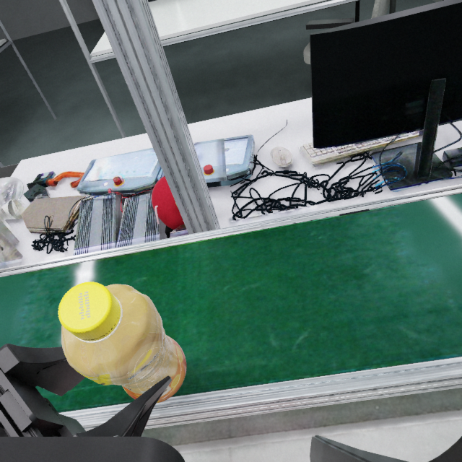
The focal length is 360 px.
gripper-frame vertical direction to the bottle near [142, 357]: down
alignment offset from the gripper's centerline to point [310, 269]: right 12.5 centimeters, down 9.8 centimeters
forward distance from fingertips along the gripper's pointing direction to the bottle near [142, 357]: 9.5 centimeters
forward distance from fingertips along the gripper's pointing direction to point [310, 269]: 37.1 centimeters
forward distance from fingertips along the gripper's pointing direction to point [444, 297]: 29.2 centimeters
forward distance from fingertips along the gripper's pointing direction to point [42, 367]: 12.3 centimeters
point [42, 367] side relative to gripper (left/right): left
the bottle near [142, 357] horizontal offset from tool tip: left 5.3 centimeters
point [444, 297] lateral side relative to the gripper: right
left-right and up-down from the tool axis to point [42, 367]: left 13.8 centimeters, down 6.3 centimeters
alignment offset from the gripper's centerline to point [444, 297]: right 27.6 centimeters, down 10.1 centimeters
